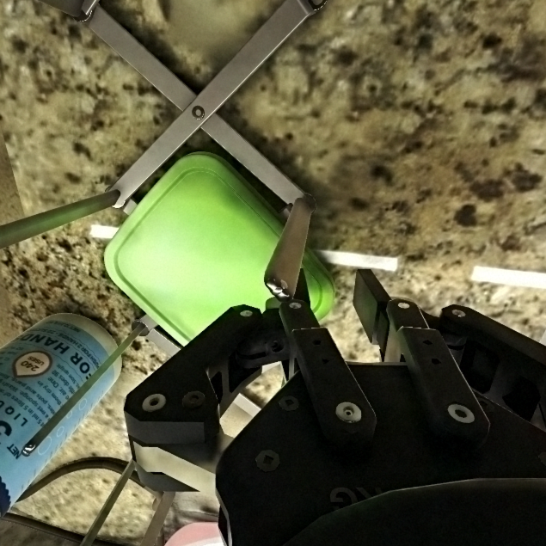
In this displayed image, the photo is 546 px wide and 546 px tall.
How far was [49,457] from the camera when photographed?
0.587ft

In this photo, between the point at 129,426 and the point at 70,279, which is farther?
the point at 70,279

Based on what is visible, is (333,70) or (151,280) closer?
(333,70)

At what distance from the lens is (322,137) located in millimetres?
159

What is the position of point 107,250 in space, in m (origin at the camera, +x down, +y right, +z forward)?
(-0.012, -0.092, 0.186)

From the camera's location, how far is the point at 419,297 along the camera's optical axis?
185 millimetres

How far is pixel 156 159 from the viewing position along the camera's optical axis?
0.166m

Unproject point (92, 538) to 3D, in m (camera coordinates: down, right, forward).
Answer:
(0.142, -0.096, 0.177)

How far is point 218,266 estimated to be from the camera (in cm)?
18.1

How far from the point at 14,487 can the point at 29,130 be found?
18.1 centimetres

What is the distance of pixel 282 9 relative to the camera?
0.132 m

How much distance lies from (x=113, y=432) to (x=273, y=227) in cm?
23.6

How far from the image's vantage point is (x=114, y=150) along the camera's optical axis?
17.8cm

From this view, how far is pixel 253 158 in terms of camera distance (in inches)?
6.30

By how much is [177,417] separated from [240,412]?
181 mm

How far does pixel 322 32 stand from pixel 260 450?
0.160 m

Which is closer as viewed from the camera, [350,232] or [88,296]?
[350,232]
